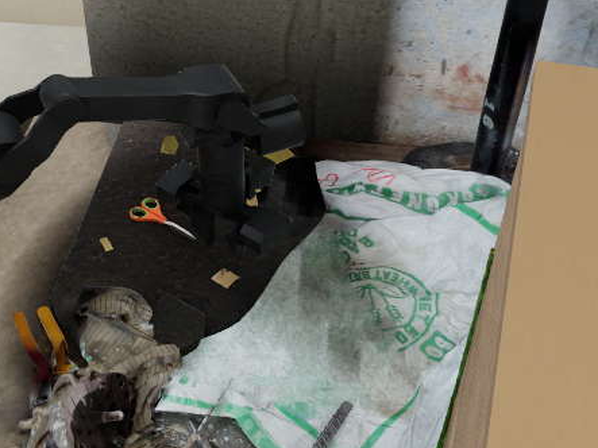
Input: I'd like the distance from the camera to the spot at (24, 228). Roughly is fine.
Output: around 1.44 m
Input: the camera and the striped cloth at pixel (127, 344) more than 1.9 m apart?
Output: no
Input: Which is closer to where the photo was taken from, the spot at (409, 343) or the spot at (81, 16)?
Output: the spot at (409, 343)
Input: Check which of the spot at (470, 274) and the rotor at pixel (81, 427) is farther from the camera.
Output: the spot at (470, 274)
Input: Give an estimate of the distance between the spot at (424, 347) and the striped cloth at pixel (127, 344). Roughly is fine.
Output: around 0.37 m
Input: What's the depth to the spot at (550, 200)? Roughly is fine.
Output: around 0.54 m
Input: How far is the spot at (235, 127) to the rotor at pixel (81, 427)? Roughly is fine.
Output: around 0.38 m
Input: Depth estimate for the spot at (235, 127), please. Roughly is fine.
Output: around 1.06 m
